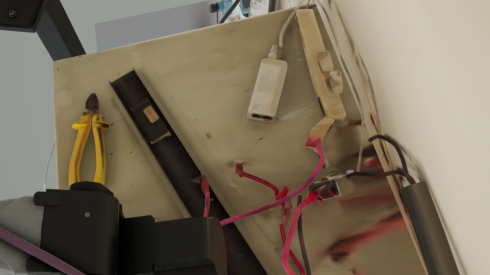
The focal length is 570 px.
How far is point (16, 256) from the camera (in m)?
0.435
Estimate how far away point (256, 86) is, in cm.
89.0
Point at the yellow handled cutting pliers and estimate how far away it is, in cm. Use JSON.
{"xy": [77, 150], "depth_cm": 87.8}
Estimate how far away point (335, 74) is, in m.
0.864
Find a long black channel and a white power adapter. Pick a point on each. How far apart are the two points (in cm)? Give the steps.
Long black channel: at (188, 179), depth ~ 85.0 cm
White power adapter: at (261, 105), depth ~ 87.0 cm
Gap in the image plane ~ 15.4 cm
Depth gap = 87.0 - 85.0 = 2.0 cm
Total distance = sqrt(gap in the image plane**2 + depth gap**2) = sqrt(15.4**2 + 2.0**2) = 15.5 cm
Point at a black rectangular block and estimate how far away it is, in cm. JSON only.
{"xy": [145, 112], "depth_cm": 91.5}
